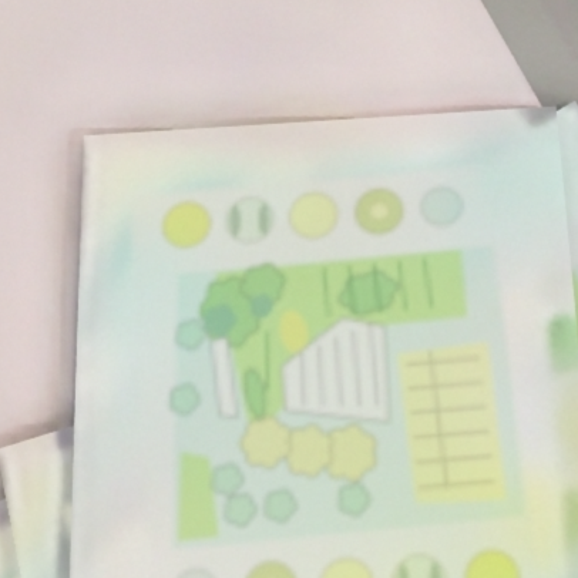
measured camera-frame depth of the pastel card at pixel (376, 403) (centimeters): 31
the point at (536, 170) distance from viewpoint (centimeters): 32
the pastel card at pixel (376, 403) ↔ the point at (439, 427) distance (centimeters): 1
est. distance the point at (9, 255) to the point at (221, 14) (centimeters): 5
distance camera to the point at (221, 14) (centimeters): 34
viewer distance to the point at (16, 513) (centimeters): 30
